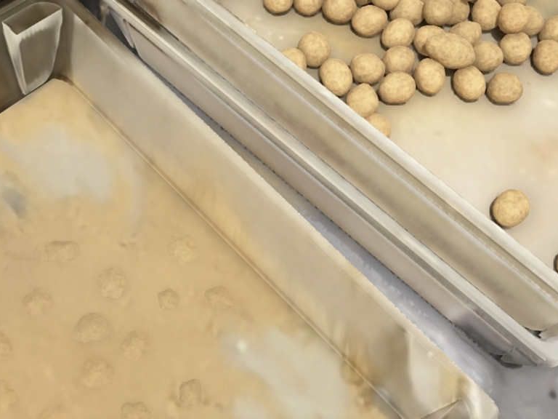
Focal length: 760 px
From the breaded ball seen at x=463, y=52, how far is point x=170, y=119 in inches? Digits only.
9.9
Determine whether the breaded ball seen at x=463, y=52 is positioned at a distance of less than 60 inches from the camera.
Yes
distance from point x=326, y=355 to point x=377, y=406 in inches? Digits only.
2.2
I'd like the distance from the camera to point x=170, y=119. Report lengths in inches. Digits only.
24.3
Guess how far point x=303, y=4 is from the lens. Report lengths in inches. Digits only.
26.4
Could you tell me how far apart point x=303, y=4 and point x=104, y=204 really are in inches? Digits only.
9.7
In the actual world, point x=30, y=33 is how far from point x=203, y=276 in inches? Digits only.
9.9
From where this photo was taken, how far away is point x=326, y=355 in inches? Digits only.
24.5
